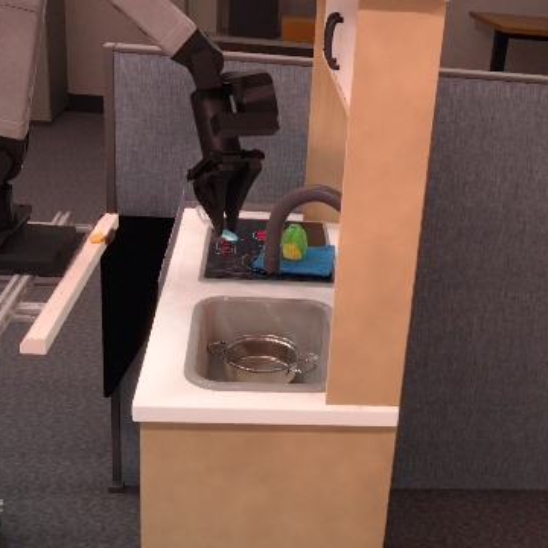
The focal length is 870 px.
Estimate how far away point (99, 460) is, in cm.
187.6
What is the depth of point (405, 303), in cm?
89.6
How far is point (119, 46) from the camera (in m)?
1.466
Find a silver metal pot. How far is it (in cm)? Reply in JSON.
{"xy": [264, 350], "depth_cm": 114.8}
